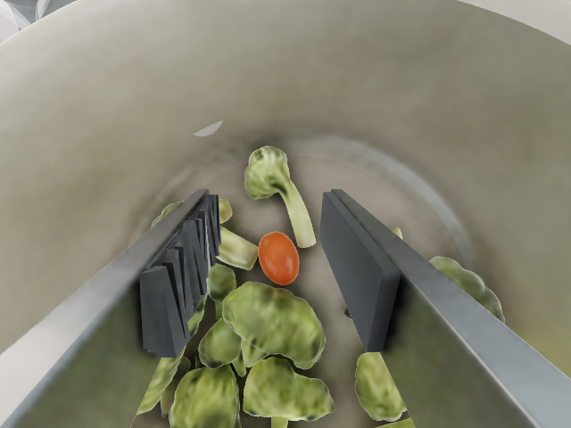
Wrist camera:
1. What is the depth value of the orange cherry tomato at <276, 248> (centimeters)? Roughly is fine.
It's 13 cm away.
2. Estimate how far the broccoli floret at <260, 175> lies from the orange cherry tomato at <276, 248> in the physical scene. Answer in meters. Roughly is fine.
Looks like 0.04 m.
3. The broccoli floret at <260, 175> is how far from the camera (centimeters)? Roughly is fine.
Its depth is about 13 cm.
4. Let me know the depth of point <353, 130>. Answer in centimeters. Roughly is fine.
Around 14 cm.
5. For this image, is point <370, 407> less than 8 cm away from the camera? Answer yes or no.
No.
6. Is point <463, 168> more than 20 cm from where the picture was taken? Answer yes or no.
No.
